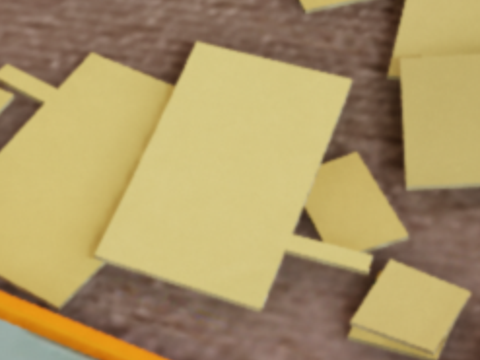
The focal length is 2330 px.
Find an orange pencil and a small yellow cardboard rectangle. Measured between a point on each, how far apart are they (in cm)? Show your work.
Orange pencil: at (76, 335), depth ≈ 48.3 cm
Small yellow cardboard rectangle: at (389, 312), depth ≈ 48.0 cm
Difference in the image plane ≈ 6.5 cm
Depth difference = 48.3 − 48.0 = 0.3 cm
Distance = √(difference in the image plane² + depth difference²) = √(6.5² + 0.3²) = 6.5 cm
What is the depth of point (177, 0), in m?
0.547
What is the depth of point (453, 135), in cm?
50.5
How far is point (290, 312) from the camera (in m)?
0.489
